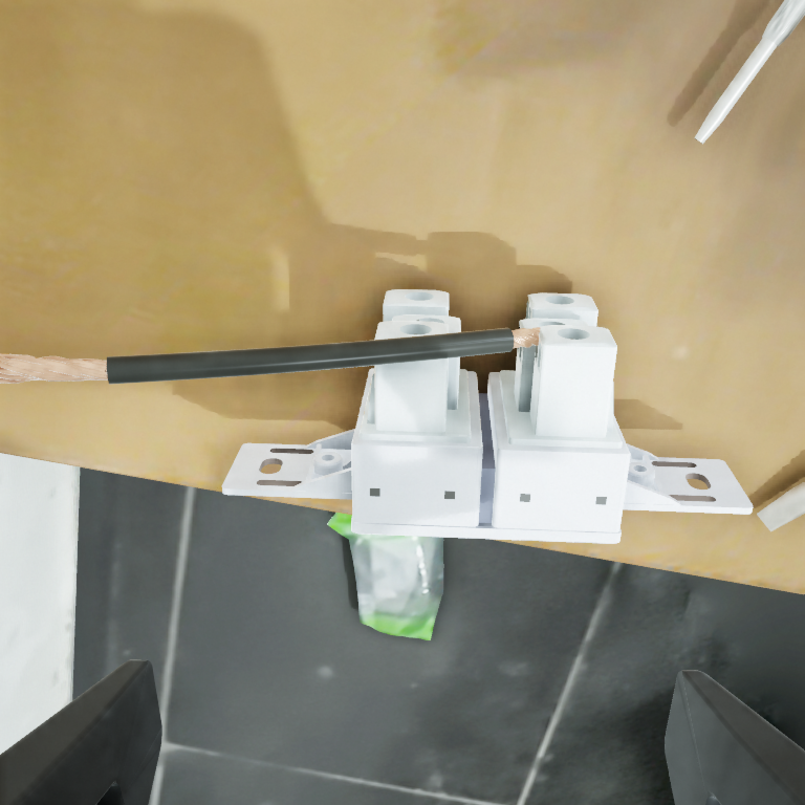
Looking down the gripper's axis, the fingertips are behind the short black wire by 1.2 inches.
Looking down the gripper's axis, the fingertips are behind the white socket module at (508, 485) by 1.6 inches.
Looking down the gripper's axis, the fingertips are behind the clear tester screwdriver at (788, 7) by 2.7 inches.
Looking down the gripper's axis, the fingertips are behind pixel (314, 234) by 3.0 inches.
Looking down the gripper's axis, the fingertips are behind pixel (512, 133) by 3.0 inches.
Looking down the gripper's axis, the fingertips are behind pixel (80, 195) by 3.1 inches.
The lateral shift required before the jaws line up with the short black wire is 1.4 inches to the left.
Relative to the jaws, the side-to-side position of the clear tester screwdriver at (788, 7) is 2.4 inches to the right.
